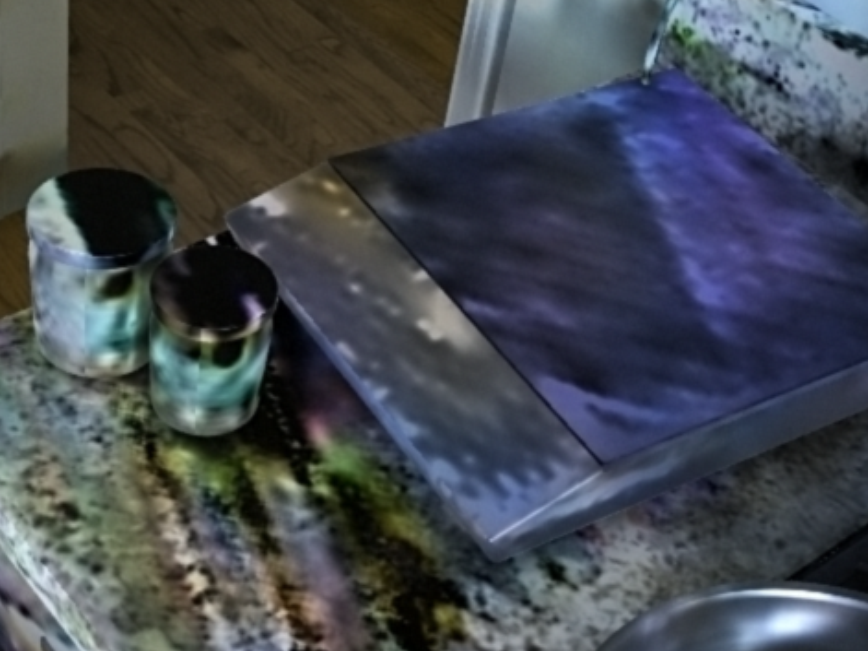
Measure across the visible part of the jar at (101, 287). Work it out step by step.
Physical span ≈ 11.9 cm
Edge pixels: (101, 168), (101, 378)
Span in pixels = 378 - 168 = 210 px
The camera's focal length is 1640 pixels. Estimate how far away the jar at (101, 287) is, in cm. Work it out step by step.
Distance = focal length · physical span / span in pixels = 1640 · 11.9 / 210 = 92.9 cm
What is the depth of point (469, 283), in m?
0.951
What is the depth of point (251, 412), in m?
0.921
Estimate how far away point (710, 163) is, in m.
1.073
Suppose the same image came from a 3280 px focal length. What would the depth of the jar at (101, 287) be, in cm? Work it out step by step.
Distance = focal length · physical span / span in pixels = 3280 · 11.9 / 210 = 185.9 cm
